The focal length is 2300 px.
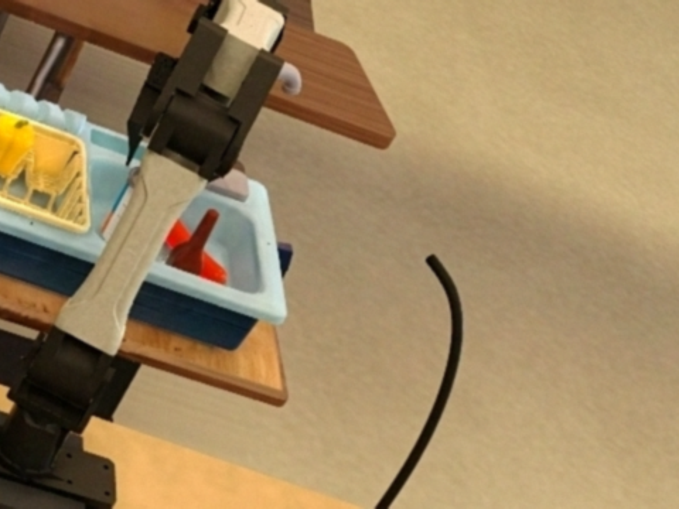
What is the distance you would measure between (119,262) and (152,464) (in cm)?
30.8

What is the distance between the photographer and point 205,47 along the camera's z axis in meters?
2.155

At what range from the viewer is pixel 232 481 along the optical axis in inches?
96.08

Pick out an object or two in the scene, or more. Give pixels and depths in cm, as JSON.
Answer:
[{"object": "yellow dish rack", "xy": [48, 153], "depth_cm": 258.6}, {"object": "grey toy faucet spout", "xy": [292, 77], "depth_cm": 265.1}, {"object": "yellow bell pepper", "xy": [20, 140], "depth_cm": 250.9}, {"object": "brown bottle", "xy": [184, 258], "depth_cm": 254.0}]

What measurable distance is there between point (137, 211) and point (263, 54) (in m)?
0.190

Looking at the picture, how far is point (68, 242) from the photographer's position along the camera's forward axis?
2441 mm

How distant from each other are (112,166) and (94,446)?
389mm

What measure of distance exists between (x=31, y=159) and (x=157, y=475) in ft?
1.333

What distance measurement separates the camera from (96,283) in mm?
2179

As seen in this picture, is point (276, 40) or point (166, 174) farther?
point (276, 40)

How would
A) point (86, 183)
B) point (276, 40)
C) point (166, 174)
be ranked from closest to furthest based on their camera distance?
point (166, 174), point (276, 40), point (86, 183)

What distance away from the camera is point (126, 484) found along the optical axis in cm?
234.9

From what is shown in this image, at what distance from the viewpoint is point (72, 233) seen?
8.064 ft

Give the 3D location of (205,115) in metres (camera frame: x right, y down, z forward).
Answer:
(-0.125, -0.130, 2.152)

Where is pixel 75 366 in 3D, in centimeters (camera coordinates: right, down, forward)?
(-25.2, 10.7, 219.0)

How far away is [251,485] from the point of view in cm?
245.0

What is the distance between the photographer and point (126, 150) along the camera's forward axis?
105.53 inches

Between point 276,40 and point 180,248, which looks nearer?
point 276,40
